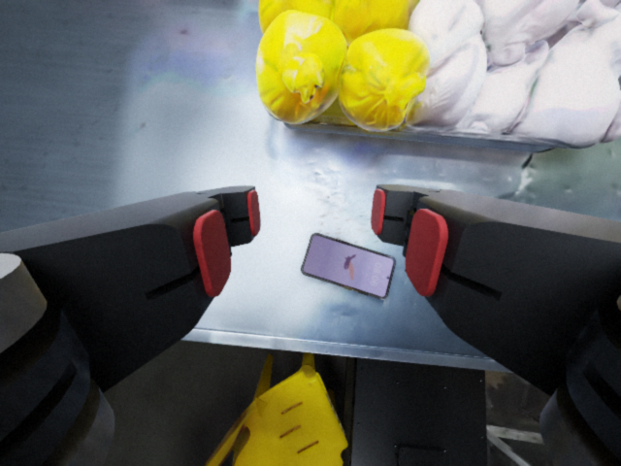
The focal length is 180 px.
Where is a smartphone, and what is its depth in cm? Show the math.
Location: (350, 265)
Edge pixels: (305, 252), (391, 279)
Apparent size = sqrt((391 - 305)**2 + (279 - 252)**2) = 90 px
Actual size ~ 16.6 cm
Distance from the camera = focal length * actual size / apparent size = 180 * 16.6 / 90 = 33.2 cm
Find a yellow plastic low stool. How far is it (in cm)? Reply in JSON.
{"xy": [260, 422], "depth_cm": 75.3}
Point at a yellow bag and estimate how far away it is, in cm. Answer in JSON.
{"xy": [300, 46], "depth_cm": 19.4}
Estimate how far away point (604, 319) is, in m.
0.035
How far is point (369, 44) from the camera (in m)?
0.219
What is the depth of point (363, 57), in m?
0.216
